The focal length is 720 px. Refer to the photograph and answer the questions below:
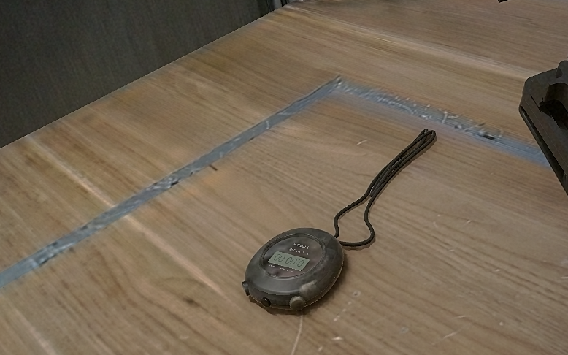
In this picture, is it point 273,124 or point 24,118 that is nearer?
point 273,124

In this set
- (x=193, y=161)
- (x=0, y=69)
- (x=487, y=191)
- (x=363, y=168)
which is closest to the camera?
(x=487, y=191)

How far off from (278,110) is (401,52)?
148mm

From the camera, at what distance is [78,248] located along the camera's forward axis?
1.870ft

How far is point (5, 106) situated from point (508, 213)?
173.9 cm

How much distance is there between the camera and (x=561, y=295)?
42.2 centimetres

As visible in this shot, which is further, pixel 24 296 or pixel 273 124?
pixel 273 124

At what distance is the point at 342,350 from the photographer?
42.4 centimetres

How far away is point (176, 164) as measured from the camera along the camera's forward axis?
0.645 meters

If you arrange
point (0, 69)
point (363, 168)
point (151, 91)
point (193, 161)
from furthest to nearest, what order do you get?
point (0, 69)
point (151, 91)
point (193, 161)
point (363, 168)

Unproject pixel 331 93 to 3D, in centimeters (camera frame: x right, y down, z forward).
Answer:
(4.6, -8.0, 69.2)

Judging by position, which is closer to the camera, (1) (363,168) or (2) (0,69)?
(1) (363,168)

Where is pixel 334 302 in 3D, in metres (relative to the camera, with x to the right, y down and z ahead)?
(0.032, 0.080, 0.459)

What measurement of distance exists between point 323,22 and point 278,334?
1.594 feet

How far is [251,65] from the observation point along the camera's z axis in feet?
2.575

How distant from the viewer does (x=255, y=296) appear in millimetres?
464

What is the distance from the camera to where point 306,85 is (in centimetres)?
71.7

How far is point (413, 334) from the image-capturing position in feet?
1.387

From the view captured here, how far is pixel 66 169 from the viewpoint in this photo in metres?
0.680

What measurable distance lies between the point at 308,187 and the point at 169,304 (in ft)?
0.488

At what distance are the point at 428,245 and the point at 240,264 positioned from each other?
0.435 ft

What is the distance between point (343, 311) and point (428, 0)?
0.493 m

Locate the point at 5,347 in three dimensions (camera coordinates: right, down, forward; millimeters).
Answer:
(-189, 115, 493)
